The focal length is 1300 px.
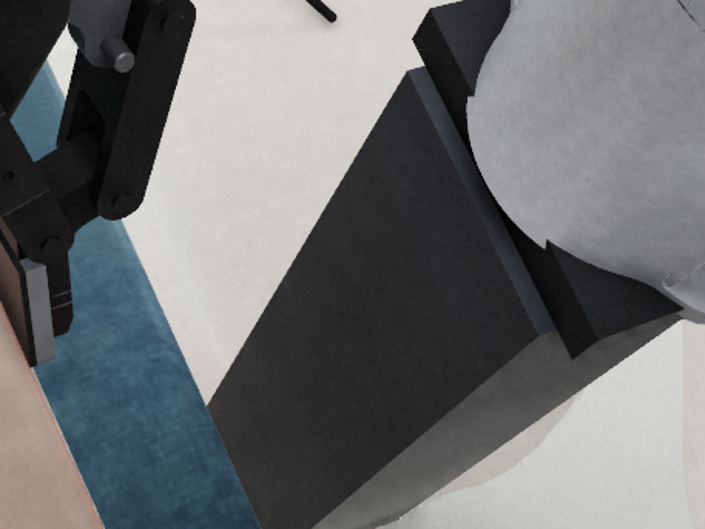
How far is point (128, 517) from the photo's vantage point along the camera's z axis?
19.34 inches

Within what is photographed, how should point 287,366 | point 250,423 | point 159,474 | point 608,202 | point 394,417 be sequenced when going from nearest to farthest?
point 159,474 < point 608,202 < point 394,417 < point 287,366 < point 250,423

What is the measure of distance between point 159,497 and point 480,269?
0.19m

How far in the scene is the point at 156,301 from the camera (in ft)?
1.74

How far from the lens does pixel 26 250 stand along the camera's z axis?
28.9 centimetres

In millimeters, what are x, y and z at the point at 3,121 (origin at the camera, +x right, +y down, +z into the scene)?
(-69, -28, 254)

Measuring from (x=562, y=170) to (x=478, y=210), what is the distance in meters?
0.06

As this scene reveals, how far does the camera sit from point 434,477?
94.6 cm

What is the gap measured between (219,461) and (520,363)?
0.18m

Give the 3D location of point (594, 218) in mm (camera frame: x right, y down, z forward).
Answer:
(101, -19, 548)

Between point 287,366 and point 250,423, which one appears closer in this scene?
point 287,366

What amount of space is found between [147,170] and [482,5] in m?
0.35

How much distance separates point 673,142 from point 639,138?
13 millimetres

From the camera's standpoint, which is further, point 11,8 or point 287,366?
point 287,366

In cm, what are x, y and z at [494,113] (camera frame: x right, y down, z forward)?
(6.1, -6.6, 56.8)

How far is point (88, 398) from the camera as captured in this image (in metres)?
0.51

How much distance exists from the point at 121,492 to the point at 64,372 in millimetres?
53

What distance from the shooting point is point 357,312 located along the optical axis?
29.34 inches

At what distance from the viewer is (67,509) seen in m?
0.30

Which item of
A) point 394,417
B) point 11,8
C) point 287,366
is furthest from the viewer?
point 287,366

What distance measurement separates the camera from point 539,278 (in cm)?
58.0

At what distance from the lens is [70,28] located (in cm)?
27.4

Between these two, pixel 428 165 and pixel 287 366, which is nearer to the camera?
pixel 428 165
